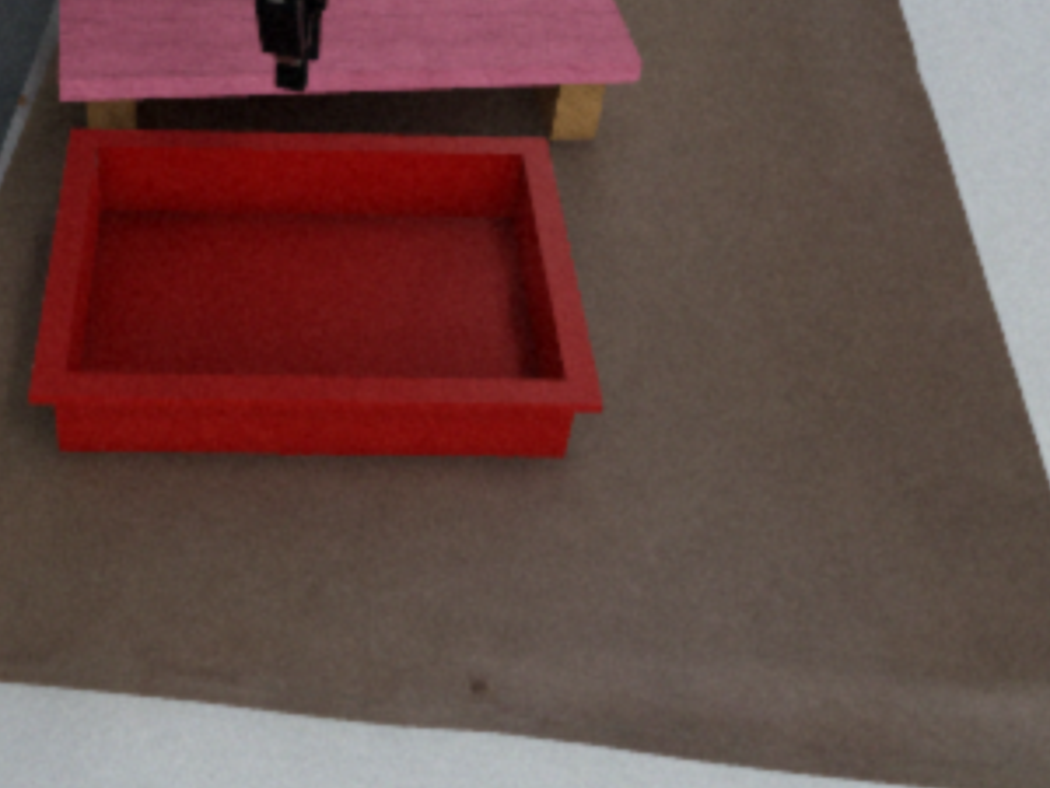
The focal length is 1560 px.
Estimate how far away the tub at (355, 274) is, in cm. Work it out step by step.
Actual span ≈ 38.2 cm
Edges: (46, 289), (580, 297)
Apparent span = sqrt((580 - 46)^2 + (297 - 289)^2) = 534 px
Depth = focal length * actual span / apparent span = 1560 * 38.2 / 534 = 111.6 cm
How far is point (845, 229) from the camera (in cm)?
129.6
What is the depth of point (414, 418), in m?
1.069
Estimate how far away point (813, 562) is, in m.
1.038
